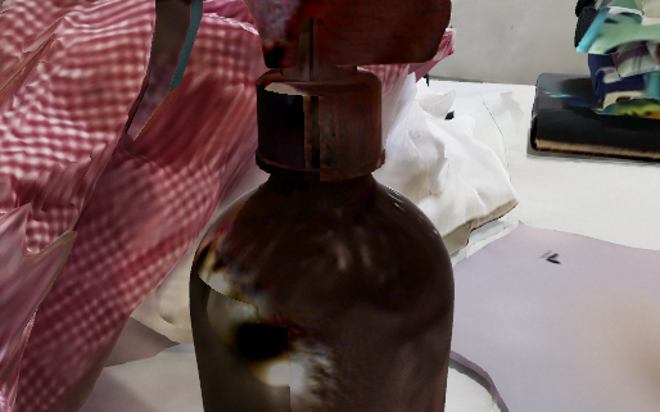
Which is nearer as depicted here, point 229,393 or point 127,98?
point 229,393

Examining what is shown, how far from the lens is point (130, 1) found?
0.298 m

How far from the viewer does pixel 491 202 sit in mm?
502

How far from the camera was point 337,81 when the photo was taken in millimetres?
173

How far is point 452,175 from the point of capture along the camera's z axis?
471 millimetres

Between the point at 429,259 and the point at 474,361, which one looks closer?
the point at 429,259

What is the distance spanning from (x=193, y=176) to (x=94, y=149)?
6.0 centimetres

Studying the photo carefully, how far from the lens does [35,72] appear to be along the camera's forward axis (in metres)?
0.280

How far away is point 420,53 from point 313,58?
2.4cm

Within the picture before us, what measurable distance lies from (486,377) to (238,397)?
192mm

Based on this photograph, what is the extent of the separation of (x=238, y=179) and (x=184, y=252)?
0.046 metres

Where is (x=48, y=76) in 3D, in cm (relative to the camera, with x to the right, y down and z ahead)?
(-10.0, -4.5, 28.0)

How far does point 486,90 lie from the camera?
0.900 meters

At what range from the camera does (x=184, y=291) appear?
36.1 cm

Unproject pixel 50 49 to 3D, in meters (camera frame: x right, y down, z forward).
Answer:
(-0.100, -0.056, 0.286)

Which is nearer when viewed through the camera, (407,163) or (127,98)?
(127,98)

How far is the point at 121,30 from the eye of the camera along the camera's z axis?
11.40 inches
